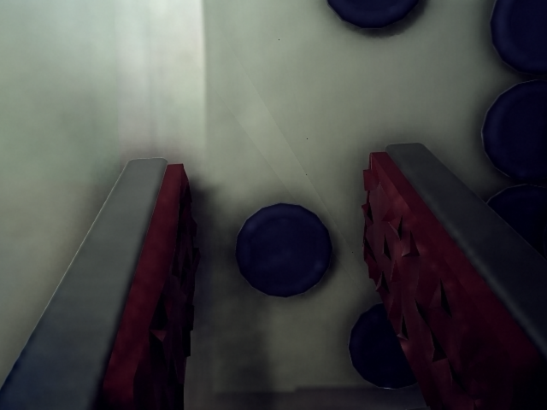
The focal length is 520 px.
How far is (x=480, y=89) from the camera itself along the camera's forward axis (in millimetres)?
80

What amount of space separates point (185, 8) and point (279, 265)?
1.59 inches

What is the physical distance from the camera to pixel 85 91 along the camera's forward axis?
0.068m

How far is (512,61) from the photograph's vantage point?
0.247 ft

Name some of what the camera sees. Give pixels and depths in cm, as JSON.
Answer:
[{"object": "dark navy button", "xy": [279, 249], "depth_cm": 7.9}]

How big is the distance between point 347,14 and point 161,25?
0.027 meters

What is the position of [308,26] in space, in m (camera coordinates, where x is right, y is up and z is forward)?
(0.005, 0.026, 0.076)

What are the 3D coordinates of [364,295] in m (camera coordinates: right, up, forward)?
(0.015, -0.015, 0.085)

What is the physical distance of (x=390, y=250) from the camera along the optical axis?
0.062 meters

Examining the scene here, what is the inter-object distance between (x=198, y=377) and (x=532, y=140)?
65 mm

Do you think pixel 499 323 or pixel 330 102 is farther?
pixel 330 102

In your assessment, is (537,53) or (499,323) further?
(537,53)

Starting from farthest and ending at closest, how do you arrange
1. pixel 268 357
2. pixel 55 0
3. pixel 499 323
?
pixel 268 357 > pixel 55 0 > pixel 499 323

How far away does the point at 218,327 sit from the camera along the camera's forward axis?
0.085 m

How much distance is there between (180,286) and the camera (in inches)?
2.22

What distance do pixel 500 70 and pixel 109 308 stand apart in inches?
2.67

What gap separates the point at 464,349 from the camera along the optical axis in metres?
0.041

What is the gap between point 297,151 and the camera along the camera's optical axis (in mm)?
80
